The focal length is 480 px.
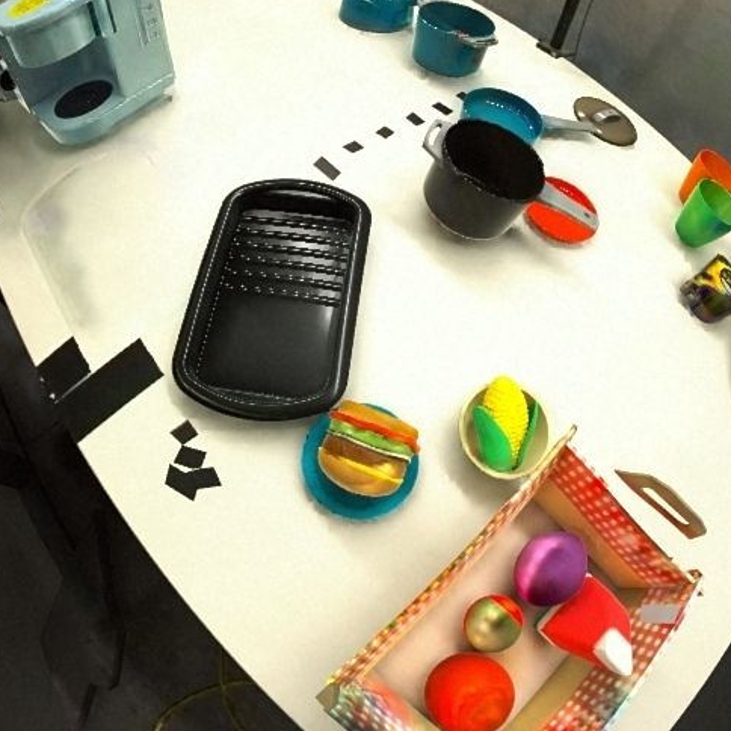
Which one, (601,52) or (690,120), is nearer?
(690,120)

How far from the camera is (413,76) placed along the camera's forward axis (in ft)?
1.999

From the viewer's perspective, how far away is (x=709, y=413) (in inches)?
17.95

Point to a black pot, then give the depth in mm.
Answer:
(468, 160), 514 mm

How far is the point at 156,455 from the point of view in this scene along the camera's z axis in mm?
392

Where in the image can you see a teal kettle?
(385, 11)

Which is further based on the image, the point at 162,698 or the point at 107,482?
the point at 162,698

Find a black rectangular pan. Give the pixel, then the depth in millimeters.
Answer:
[268, 313], 448 millimeters

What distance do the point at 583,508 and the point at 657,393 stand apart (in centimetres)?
19.9

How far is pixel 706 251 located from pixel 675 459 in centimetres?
32.4

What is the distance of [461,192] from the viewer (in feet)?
1.418

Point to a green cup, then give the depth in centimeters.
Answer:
[695,228], 51.0 centimeters

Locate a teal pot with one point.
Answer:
(435, 21)

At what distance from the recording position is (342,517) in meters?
0.388

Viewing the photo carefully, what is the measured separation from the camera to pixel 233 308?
0.447m

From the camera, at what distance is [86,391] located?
40.6cm

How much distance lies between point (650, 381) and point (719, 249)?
29.0 centimetres

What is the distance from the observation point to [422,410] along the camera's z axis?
0.428m

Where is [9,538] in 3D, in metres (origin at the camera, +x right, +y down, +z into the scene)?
(-0.966, 0.445, 1.001)

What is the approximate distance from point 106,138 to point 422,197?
41.7 centimetres

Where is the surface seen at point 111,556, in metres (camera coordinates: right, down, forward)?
(-0.639, 0.463, 1.024)

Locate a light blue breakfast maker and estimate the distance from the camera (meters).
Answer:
[101, 47], 0.489 meters

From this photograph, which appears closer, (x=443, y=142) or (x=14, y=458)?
(x=443, y=142)
